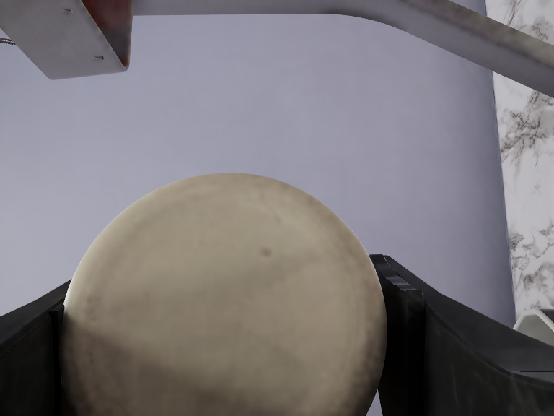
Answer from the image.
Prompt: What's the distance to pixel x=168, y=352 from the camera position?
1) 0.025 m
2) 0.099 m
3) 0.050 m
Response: 2)

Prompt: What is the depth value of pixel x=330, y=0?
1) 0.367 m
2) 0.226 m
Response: 2)

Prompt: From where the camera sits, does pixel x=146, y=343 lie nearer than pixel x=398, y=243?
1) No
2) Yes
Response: 2)

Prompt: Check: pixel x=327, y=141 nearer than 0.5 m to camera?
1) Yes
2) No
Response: 2)

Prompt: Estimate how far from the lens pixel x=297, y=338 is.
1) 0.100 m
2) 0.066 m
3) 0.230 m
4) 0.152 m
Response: 1)

